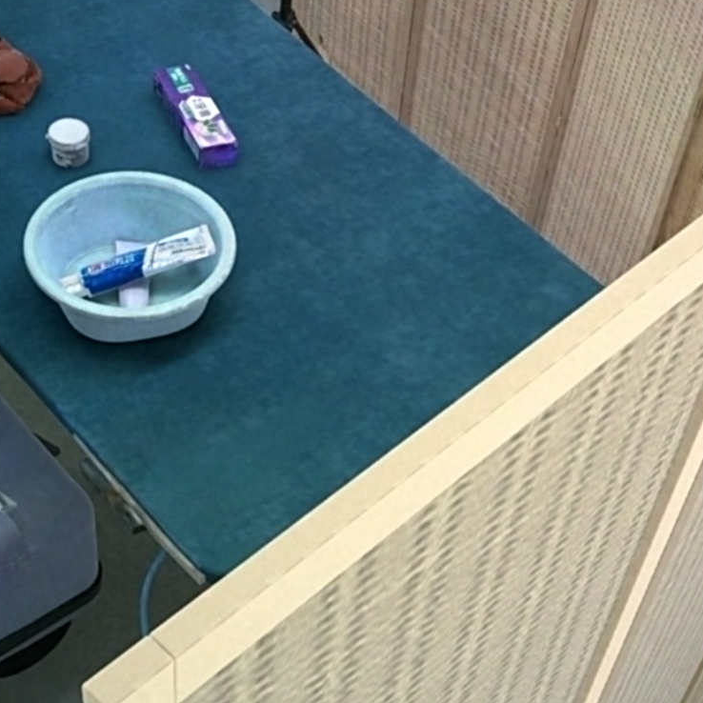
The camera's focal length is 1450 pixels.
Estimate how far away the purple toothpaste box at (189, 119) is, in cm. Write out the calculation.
Real size ≈ 6.6 cm
Opposite edges: (176, 128), (215, 104)
Size in pixels = √((215 − 176)² + (128 − 104)²) = 46 px
Depth = focal length × real size ÷ size in pixels = 1450 × 6.6 ÷ 46 = 208.0 cm
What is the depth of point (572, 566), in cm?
93.0
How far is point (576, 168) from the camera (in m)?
2.64
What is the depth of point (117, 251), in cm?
190.2
